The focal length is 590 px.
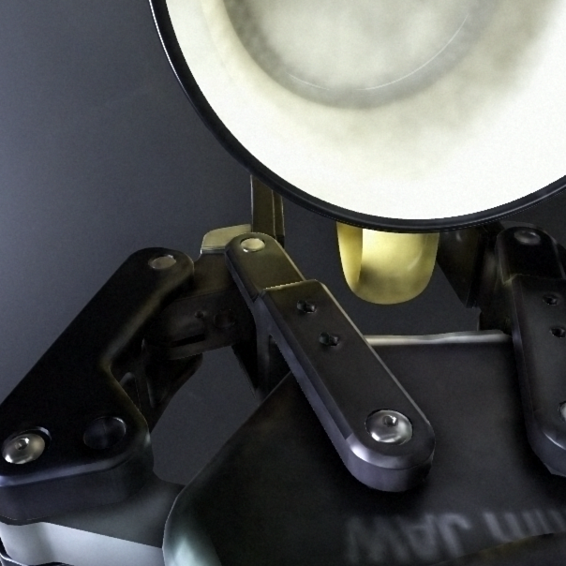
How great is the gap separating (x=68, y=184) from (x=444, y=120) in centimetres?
11.8

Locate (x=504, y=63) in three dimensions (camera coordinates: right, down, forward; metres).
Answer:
(0.054, -0.054, 0.144)

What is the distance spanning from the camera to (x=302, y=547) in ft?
0.228

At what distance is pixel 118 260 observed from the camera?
0.667 feet

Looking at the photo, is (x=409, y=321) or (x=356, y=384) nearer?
(x=356, y=384)

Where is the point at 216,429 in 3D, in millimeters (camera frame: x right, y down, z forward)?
(-27, 59, 240)

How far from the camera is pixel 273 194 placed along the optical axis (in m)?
0.150

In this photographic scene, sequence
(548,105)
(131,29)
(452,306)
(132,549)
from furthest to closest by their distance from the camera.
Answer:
(452,306) → (131,29) → (548,105) → (132,549)

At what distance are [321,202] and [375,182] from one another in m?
0.014

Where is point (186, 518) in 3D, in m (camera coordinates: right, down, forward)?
(-0.012, 0.029, 0.074)

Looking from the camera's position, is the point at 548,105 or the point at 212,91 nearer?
the point at 212,91

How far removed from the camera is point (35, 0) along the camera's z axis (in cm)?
16.4

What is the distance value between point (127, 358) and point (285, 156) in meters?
0.045

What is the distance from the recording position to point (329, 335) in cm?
9.2

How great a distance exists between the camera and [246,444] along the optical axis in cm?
8.3

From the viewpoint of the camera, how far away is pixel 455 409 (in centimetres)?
8.8

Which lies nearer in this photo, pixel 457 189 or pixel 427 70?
pixel 457 189

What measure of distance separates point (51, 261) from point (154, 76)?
7.3 centimetres

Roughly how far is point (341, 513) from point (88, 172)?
0.488 ft

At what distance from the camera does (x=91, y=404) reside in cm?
8.5

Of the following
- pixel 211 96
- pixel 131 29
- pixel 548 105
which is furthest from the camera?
pixel 131 29

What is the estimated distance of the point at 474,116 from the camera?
137mm
